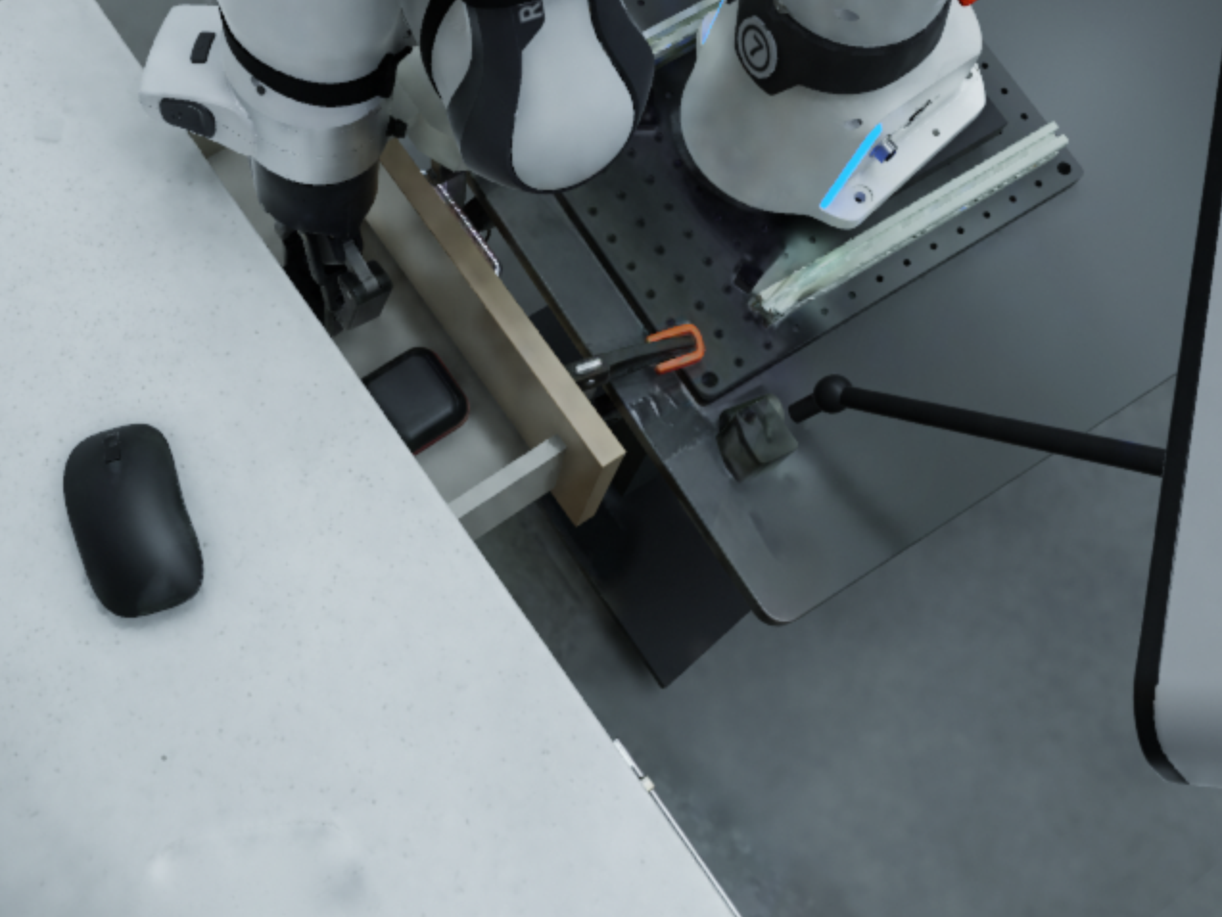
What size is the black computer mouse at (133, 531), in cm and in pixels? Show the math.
Physical span ~ 11.1 cm
Opposite edges: (103, 430), (158, 611)
Apparent span = sqrt((158 - 103)**2 + (611 - 430)**2) = 189 px
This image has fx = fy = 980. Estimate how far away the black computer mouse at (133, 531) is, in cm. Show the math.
Distance = focal length * physical span / apparent span = 980 * 11.1 / 189 = 57.6 cm
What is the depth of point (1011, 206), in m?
0.732
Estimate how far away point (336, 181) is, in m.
0.541
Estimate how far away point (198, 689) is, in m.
0.540
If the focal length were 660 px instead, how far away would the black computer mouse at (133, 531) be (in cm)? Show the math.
Distance = focal length * physical span / apparent span = 660 * 11.1 / 189 = 38.8 cm
